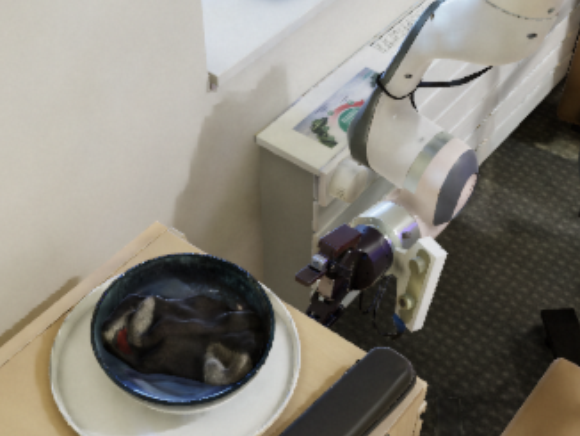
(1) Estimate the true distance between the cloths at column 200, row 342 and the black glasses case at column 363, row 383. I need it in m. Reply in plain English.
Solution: Approximately 0.18 metres.
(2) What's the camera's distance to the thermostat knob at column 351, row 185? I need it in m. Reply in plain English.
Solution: About 1.38 metres.
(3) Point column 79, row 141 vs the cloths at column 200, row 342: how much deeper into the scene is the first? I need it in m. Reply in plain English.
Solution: 0.17 metres, approximately.
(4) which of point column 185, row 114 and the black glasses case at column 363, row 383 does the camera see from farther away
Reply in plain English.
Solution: Point column 185, row 114, by depth.
